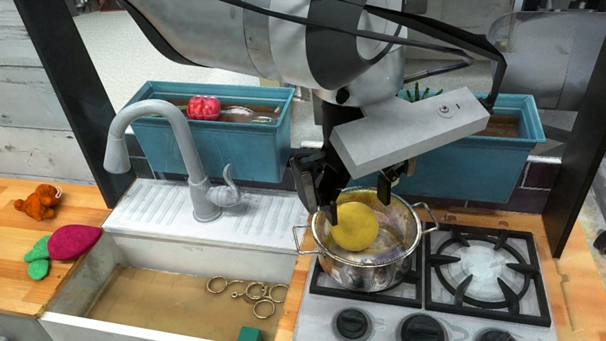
Operator: How far into the scene is the orange toy at x=33, y=202, counting from the camera?
[A] 70cm [B] 33cm [C] 144cm
Robot: [A] 70cm
Operator: From the camera's point of view, is point x=212, y=69 or the stove knob at x=356, y=322 farther away?
[A] point x=212, y=69 [B] the stove knob at x=356, y=322
Robot: [A] point x=212, y=69
Operator: The yellow ball at x=347, y=232 and the metal rings at x=252, y=297: which is further from the camera?
[A] the yellow ball [B] the metal rings
Robot: [B] the metal rings
Operator: Camera-wise, point x=172, y=282 or point x=586, y=247, which is closer?
[A] point x=172, y=282 [B] point x=586, y=247
Robot: [B] point x=586, y=247
Operator: please estimate depth for point x=186, y=40
[A] 30cm [B] 21cm
Robot: [A] 30cm
Operator: Of point x=95, y=204 and point x=306, y=132, which sits deeper in the scene?
[A] point x=95, y=204 [B] point x=306, y=132
Robot: [B] point x=306, y=132
Operator: Straight-line distance, the orange toy at x=33, y=202 to the yellow ball at x=347, y=232?
[A] 99cm [B] 51cm [C] 192cm
Robot: [B] 51cm
Operator: Is point x=170, y=214 less than 40cm out from the lens?
[A] Yes [B] No
Robot: [B] No
